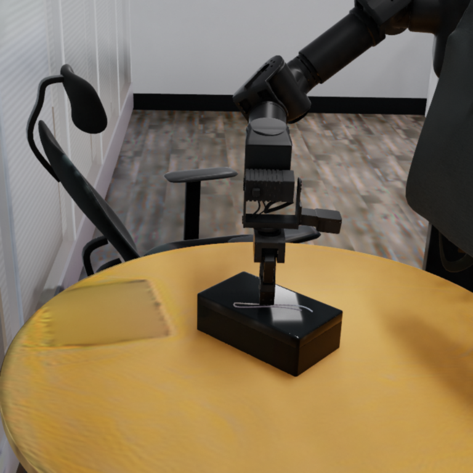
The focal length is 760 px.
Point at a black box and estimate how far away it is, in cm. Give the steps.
Location: (292, 339)
Opposite edges: (197, 294), (335, 350)
Size in pixels = √((335 - 197)² + (350 - 294)²) = 149 px
Physical size ≈ 28.0 cm
Distance from the camera = focal length · physical size / size in pixels = 760 · 28.0 / 149 = 142.8 cm
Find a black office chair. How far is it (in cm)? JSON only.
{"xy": [93, 120], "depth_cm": 183.8}
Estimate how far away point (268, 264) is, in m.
1.332
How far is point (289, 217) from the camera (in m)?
1.355
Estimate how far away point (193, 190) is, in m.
2.431
